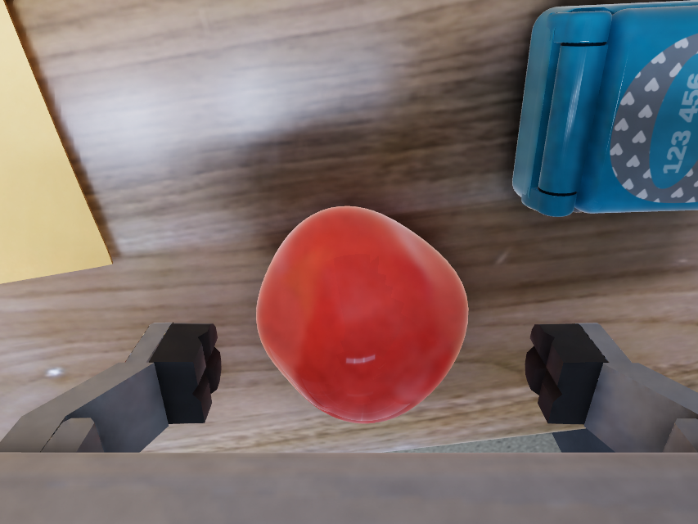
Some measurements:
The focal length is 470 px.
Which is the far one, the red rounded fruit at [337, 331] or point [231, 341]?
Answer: point [231, 341]
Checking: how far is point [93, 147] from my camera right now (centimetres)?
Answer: 14.1
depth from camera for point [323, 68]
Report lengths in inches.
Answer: 5.2
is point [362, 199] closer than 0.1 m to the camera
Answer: Nope
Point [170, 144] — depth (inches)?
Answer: 5.5
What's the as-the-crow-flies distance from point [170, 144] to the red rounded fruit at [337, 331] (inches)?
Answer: 3.1
